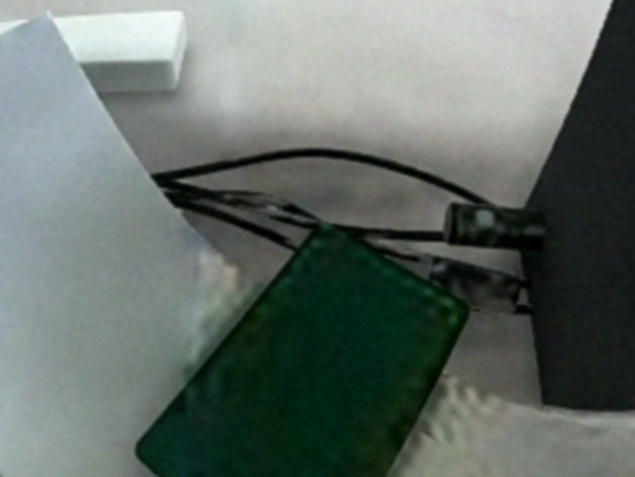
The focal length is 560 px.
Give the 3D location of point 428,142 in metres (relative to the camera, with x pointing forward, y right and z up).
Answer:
(0.373, 0.075, 0.064)

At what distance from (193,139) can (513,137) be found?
223 mm

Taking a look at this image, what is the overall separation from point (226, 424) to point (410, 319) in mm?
63

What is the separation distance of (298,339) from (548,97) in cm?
34.1

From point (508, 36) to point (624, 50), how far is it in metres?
0.28

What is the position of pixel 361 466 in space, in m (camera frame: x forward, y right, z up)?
(0.143, 0.012, -0.061)

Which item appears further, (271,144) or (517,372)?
(271,144)

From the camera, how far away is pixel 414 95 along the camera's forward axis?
1.319 feet

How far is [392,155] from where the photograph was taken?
36.3 centimetres

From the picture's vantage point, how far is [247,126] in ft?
1.22

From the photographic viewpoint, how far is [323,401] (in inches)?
6.05

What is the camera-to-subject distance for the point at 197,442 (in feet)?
0.47

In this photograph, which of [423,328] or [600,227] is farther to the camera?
[600,227]

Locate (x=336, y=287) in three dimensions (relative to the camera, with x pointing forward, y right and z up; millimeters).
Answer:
(176, 6, -15)

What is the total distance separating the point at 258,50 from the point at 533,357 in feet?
0.99

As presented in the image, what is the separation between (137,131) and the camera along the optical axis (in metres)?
0.36

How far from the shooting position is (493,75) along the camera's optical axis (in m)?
0.42

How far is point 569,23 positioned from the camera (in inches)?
19.14

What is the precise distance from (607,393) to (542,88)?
28.9 cm

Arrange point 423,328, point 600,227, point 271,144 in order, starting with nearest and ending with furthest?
point 423,328, point 600,227, point 271,144

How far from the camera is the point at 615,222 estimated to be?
208mm

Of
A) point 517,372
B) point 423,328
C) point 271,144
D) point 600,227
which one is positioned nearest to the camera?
point 423,328

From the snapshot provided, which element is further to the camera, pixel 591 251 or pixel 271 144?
pixel 271 144
